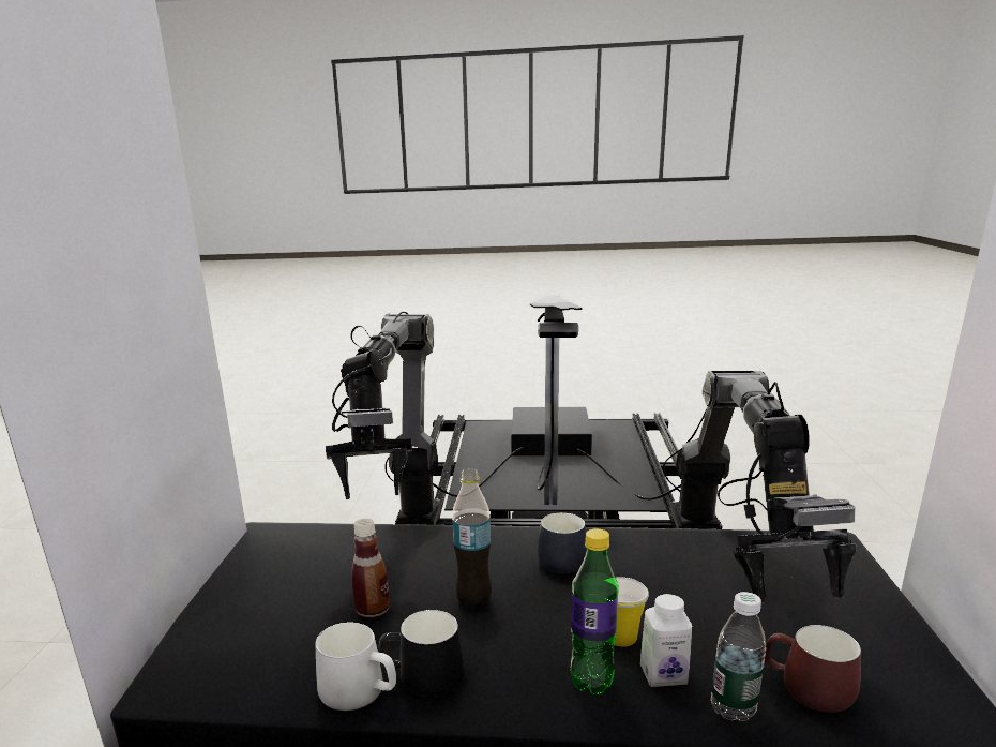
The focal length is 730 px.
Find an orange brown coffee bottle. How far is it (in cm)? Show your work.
Position in the image: (367, 567)
Opposite edges: (362, 518), (373, 617)
Span in the image = sqrt((373 - 362)^2 + (617 - 518)^2) = 100 px
True span ≈ 17.0 cm
Depth = focal length * true span / span in the image = 730 * 17.0 / 100 = 124.1 cm
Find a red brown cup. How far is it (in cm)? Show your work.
Position in the image: (809, 678)
Opposite edges: (771, 668), (860, 668)
Span in the image = 860 - 771 = 89 px
True span ≈ 12.0 cm
Depth = focal length * true span / span in the image = 730 * 12.0 / 89 = 98.4 cm
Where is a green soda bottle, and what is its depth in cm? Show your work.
Position in the image: (598, 637)
Opposite edges: (572, 611), (617, 612)
Span in the image = sqrt((617 - 572)^2 + (612 - 611)^2) = 45 px
True span ≈ 6.1 cm
Depth = focal length * true span / span in the image = 730 * 6.1 / 45 = 99.0 cm
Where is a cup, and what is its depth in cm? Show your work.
Position in the image: (422, 632)
Opposite edges: (406, 619), (455, 688)
Span in the image = sqrt((455 - 406)^2 + (688 - 619)^2) = 85 px
True span ≈ 12.1 cm
Depth = focal length * true span / span in the image = 730 * 12.1 / 85 = 103.9 cm
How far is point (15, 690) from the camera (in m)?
2.244
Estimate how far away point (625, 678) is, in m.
1.059
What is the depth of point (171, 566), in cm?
123.0
